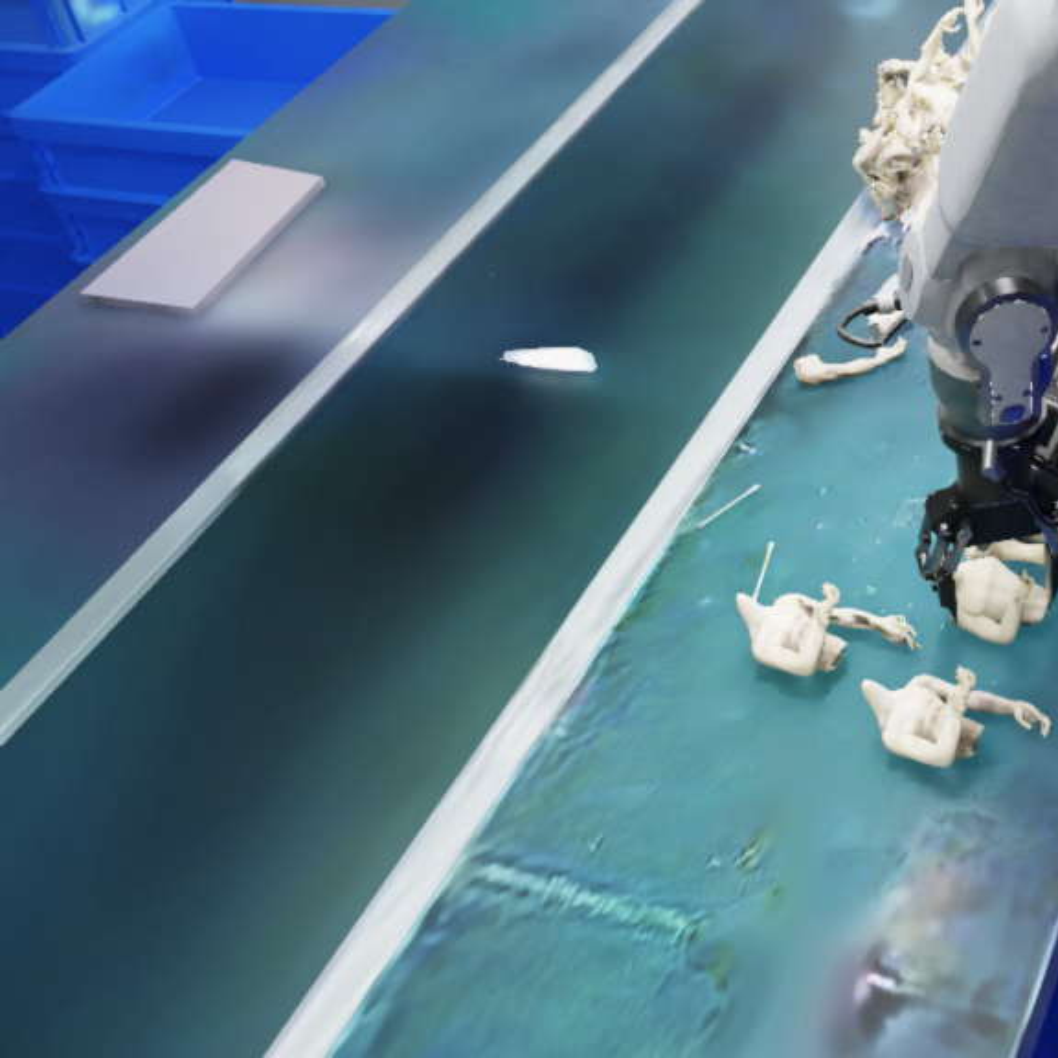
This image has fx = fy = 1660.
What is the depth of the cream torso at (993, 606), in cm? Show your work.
Actual size ≈ 5.3 cm
Edges: (979, 637), (1010, 571)
Size in the image = sqrt((1010 - 979)^2 + (637 - 571)^2) = 73 px
Depth = focal length * actual size / size in the image = 1660 * 5.3 / 73 = 120.5 cm
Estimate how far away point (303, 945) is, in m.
1.092
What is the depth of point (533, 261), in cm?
170.8
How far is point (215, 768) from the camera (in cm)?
122.9
